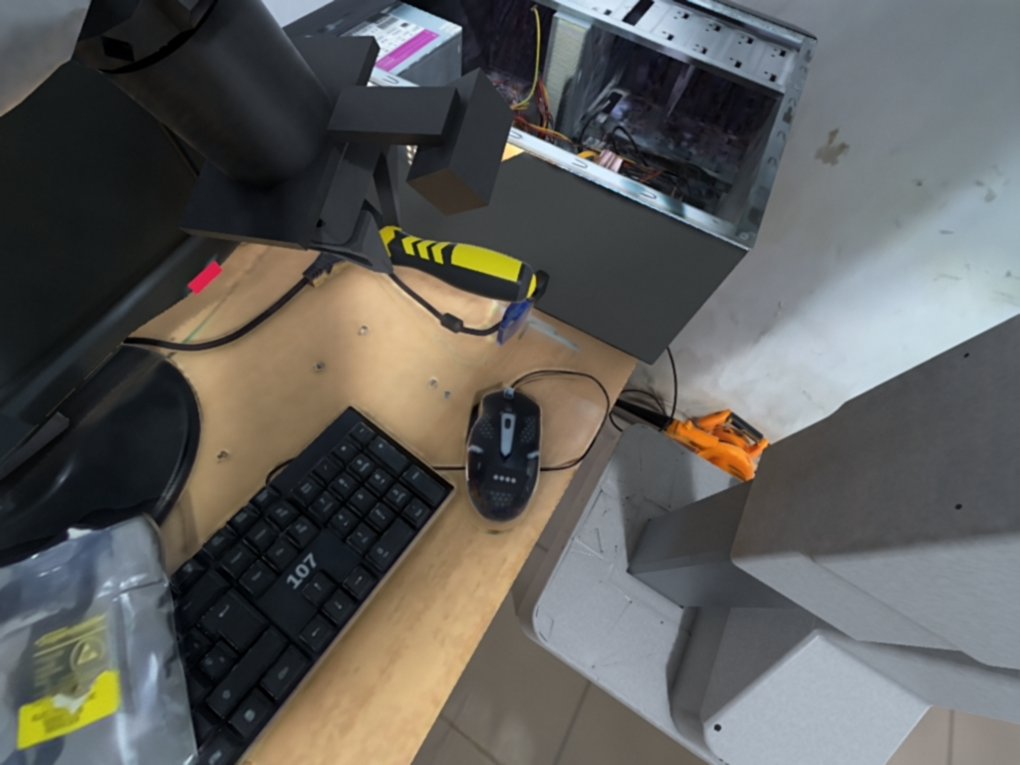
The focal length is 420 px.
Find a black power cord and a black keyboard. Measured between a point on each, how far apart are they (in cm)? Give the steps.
Black power cord: at (324, 267), depth ~ 43.3 cm
Black keyboard: at (282, 573), depth ~ 30.4 cm
Difference in the image plane ~ 25.6 cm
Depth difference = 43.3 - 30.4 = 12.9 cm
Distance = sqrt(difference in the image plane**2 + depth difference**2) = sqrt(25.6**2 + 12.9**2) = 28.7 cm
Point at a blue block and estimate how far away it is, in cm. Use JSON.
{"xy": [510, 318], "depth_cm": 38.0}
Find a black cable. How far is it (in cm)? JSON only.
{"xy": [452, 322], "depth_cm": 39.1}
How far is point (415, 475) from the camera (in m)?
0.342
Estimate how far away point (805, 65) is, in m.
0.441
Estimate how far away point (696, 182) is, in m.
0.583
